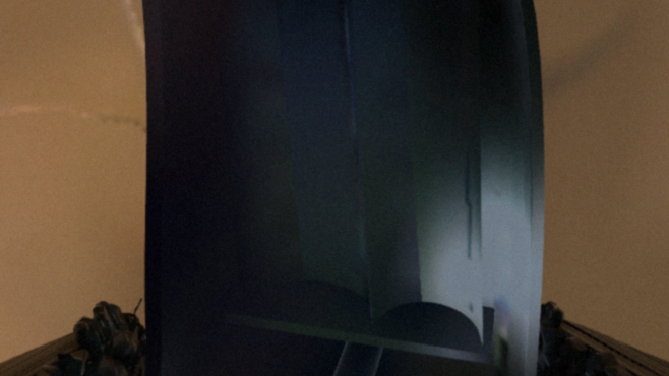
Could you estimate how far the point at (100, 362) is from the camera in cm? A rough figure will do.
9 cm.
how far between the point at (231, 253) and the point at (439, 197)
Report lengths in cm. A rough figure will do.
3 cm.
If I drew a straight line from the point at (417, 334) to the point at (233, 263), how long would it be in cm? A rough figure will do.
3 cm.
